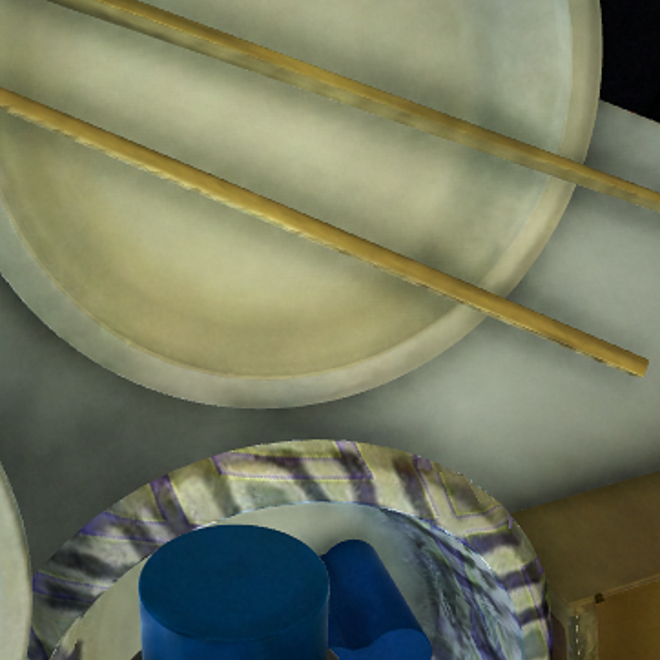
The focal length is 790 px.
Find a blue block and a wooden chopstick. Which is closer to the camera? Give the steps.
Blue block: at (248, 602), depth ≈ 11.5 cm
Wooden chopstick: at (152, 22), depth ≈ 16.1 cm
Comparison: 11.5 < 16.1
Closer: blue block
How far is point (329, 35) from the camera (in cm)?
18.7
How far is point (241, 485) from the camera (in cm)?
17.7
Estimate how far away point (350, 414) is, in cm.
22.2
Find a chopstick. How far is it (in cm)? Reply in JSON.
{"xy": [270, 212], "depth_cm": 17.8}
